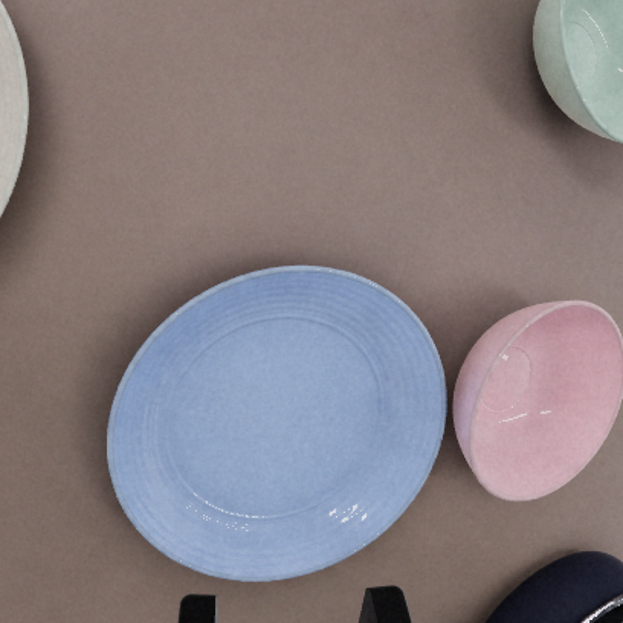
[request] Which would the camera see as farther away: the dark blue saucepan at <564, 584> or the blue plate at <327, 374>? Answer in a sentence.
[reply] For the dark blue saucepan at <564, 584> versus the blue plate at <327, 374>, the deeper object is the dark blue saucepan.
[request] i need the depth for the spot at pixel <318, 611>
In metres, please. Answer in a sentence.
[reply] Relative to the camera, the spot at pixel <318, 611> sits at a depth of 0.402 m.
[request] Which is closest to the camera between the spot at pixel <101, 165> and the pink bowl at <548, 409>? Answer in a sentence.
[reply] Between the pink bowl at <548, 409> and the spot at pixel <101, 165>, the nearer to the camera turns out to be the spot at pixel <101, 165>.
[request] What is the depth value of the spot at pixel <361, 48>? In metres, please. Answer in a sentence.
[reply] The z-distance from the camera to the spot at pixel <361, 48> is 0.314 m.
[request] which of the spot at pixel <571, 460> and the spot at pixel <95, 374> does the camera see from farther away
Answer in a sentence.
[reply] Given the spot at pixel <571, 460> and the spot at pixel <95, 374>, the farther one from the lens is the spot at pixel <571, 460>.
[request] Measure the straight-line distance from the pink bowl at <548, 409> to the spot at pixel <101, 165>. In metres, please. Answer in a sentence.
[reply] distance from the pink bowl at <548, 409> to the spot at pixel <101, 165> is roughly 0.345 m
